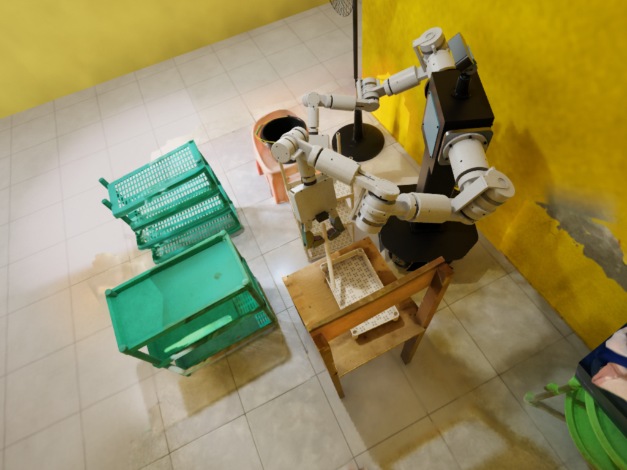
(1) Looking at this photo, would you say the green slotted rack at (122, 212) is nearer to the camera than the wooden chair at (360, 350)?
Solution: no
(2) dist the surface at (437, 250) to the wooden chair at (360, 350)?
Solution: 0.84 metres
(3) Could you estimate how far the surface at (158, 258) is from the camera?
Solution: 2.24 metres
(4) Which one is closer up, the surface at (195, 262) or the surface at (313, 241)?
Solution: the surface at (313, 241)
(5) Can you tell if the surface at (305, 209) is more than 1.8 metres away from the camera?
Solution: no
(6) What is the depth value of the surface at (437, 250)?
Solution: 1.88 metres
